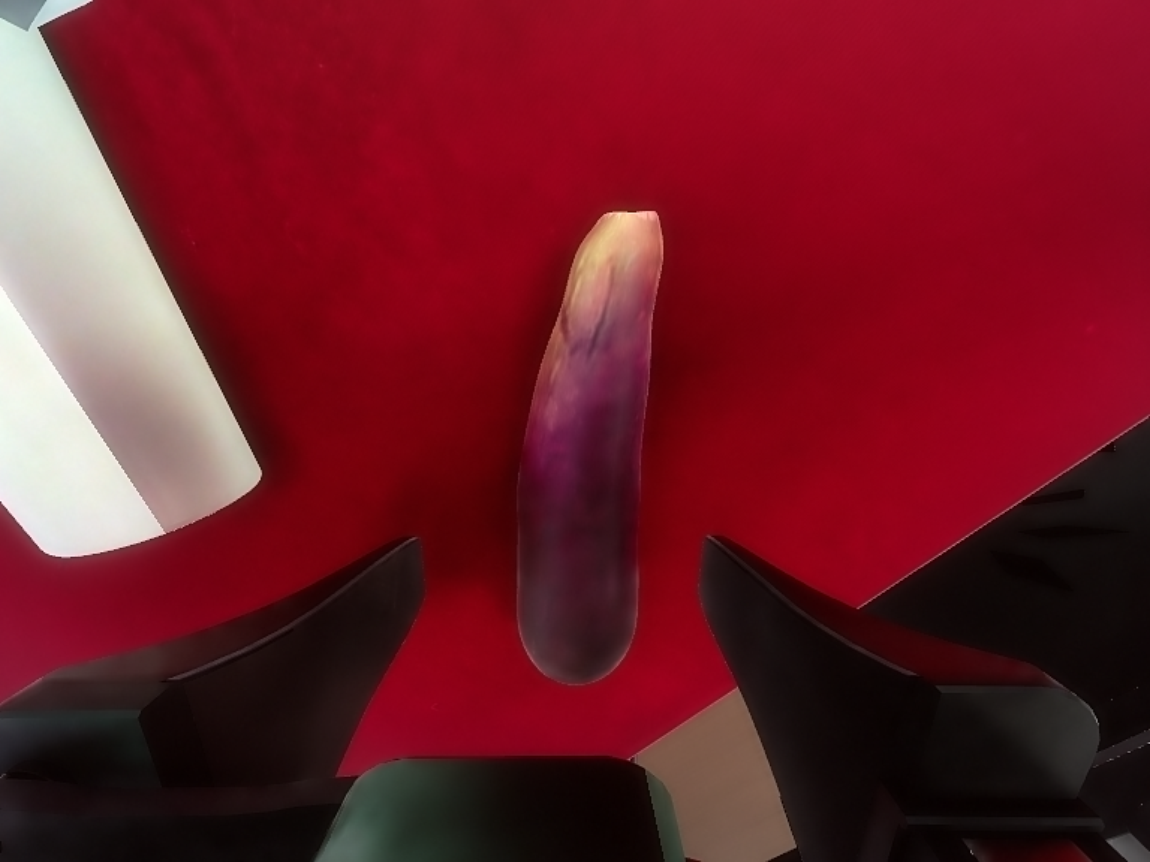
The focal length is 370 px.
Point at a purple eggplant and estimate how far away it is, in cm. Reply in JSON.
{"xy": [581, 433], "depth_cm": 9.7}
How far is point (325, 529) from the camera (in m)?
0.150
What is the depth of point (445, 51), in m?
0.095
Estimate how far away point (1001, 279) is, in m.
0.117
